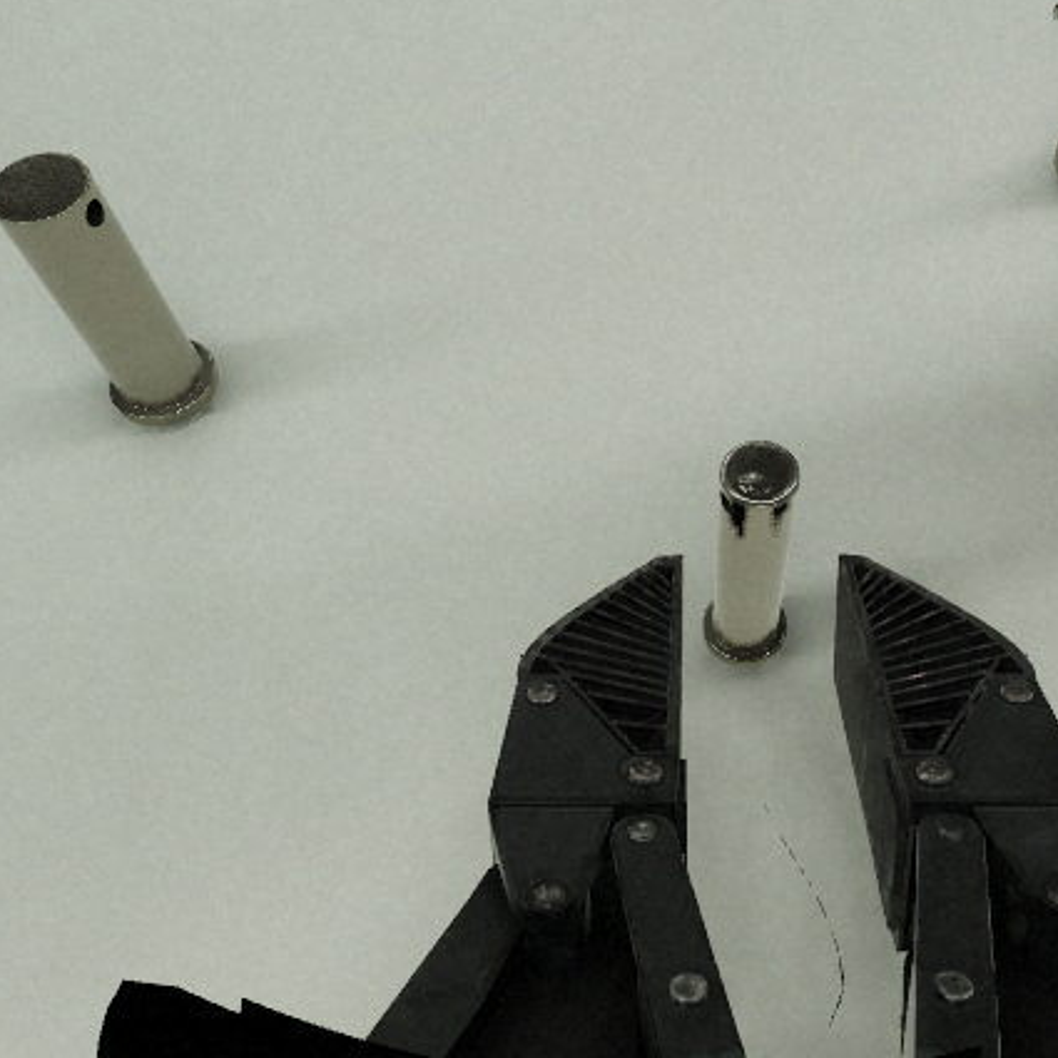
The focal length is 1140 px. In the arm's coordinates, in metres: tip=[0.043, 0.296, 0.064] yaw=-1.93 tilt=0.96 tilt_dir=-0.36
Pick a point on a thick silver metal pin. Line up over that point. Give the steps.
Thick silver metal pin: at (113, 280)
Spot straight below the gripper: (750, 678)
Gap right in the picture ~ -0.133 m
Gap up in the picture ~ 0.071 m
Picture right, in the arm's axes = (cos(yaw), sin(yaw)) = (cos(-1.93), sin(-1.93)) = (-0.352, -0.936)
Picture up, in the arm's axes = (-sin(yaw), cos(yaw)) = (0.936, -0.352)
Move = gap right * picture right + gap up * picture up = -0.133 * (-0.352, -0.936) + 0.071 * (0.936, -0.352) = (0.113, 0.099) m
New position = tip + move = (0.043, 0.296) + (0.113, 0.099) = (0.156, 0.395) m
Distance to move = sqrt(0.113**2 + 0.099**2) = 0.150 m
Lined up to begin with (within 0.02 m)? 0.150 >= 0.02, so no
